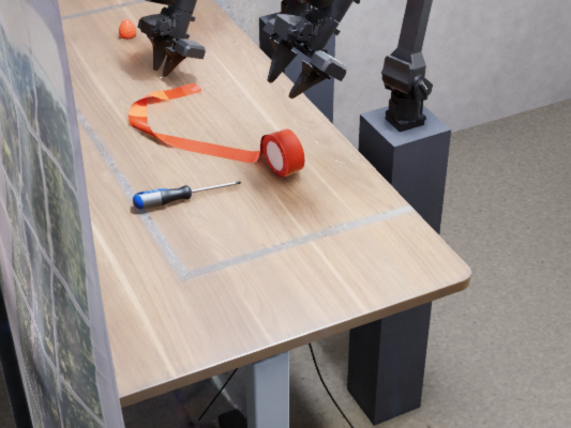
1. Distance between the point at (x=493, y=301) and the red ribbon at (x=276, y=144) please
In feet, please.
About 4.1 feet.
2. From this vantage point, how far off is the red ribbon at (x=276, y=144) (feet)?
Around 6.7 feet.
3. Which has the larger depth value, the point at (x=63, y=144) or the point at (x=350, y=172)?
The point at (x=350, y=172) is more distant.
4. how far away is the point at (x=229, y=247) from the camera in this shot
In feet, please.
Its depth is about 6.3 feet.
5. State how much farther from the camera the point at (x=493, y=301) is than the point at (x=117, y=90). In feet, please.
Something like 2.4 feet.
6. Compared with the point at (x=73, y=273), is the point at (x=382, y=214) closer to the camera?
No
